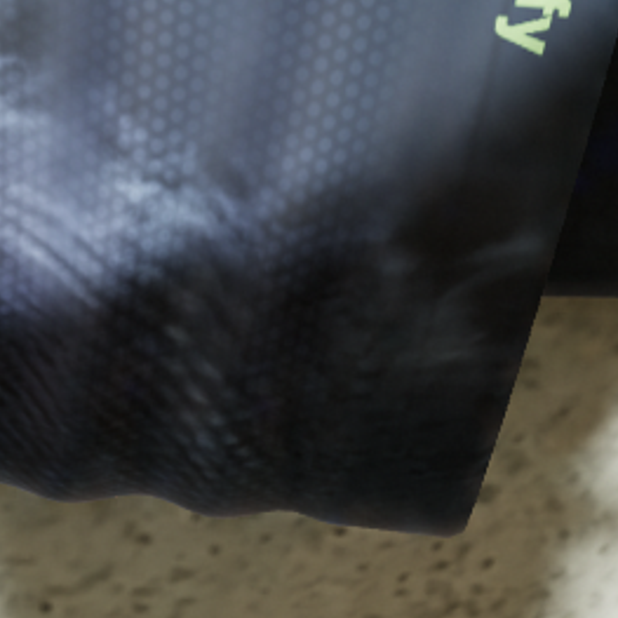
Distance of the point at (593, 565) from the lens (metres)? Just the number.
0.280
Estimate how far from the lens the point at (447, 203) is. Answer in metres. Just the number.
0.138
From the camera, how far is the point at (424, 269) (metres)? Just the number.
0.141
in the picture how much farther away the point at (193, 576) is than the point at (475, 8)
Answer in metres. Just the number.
0.115
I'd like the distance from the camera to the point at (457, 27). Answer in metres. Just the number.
0.135
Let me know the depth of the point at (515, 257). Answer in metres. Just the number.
0.140
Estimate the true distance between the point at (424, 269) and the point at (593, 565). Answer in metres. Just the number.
0.155
